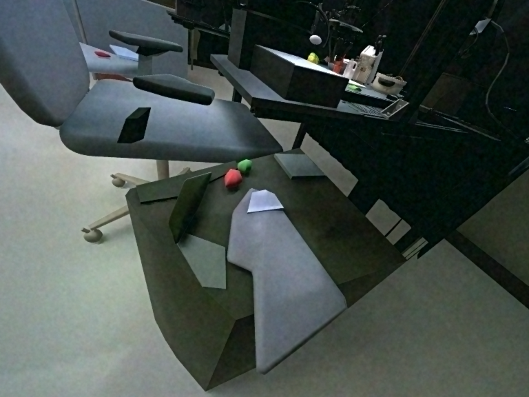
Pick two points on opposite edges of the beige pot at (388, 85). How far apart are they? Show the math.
True size ≈ 10.8 cm
Edge pixels: (374, 80), (401, 90)
Size in pixels = √((401 - 374)² + (90 - 80)²) = 29 px
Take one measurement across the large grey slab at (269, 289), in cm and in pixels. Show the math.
True size ≈ 17.6 cm
Edge pixels: (230, 230), (306, 343)
Size in pixels = √((306 - 230)² + (343 - 230)²) = 136 px
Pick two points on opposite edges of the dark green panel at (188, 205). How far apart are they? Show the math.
True size ≈ 3.6 cm
Edge pixels: (176, 201), (197, 209)
Size in pixels = √((197 - 176)² + (209 - 201)²) = 22 px
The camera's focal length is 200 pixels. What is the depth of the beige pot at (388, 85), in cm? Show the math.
Distance from the camera = focal length × true size / size in pixels = 200 × 10.8 / 29 = 74.5 cm
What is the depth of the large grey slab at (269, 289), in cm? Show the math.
Distance from the camera = focal length × true size / size in pixels = 200 × 17.6 / 136 = 25.9 cm
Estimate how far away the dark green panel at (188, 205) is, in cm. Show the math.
Distance from the camera = focal length × true size / size in pixels = 200 × 3.6 / 22 = 32.7 cm
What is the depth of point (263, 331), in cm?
22.3
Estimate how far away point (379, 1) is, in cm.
110.1
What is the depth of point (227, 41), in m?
1.114
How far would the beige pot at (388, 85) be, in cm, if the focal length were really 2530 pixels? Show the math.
Distance from the camera = focal length × true size / size in pixels = 2530 × 10.8 / 29 = 942.2 cm
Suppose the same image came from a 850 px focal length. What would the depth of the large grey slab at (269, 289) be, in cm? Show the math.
Distance from the camera = focal length × true size / size in pixels = 850 × 17.6 / 136 = 110.0 cm
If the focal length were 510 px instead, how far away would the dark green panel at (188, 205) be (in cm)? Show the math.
Distance from the camera = focal length × true size / size in pixels = 510 × 3.6 / 22 = 83.5 cm
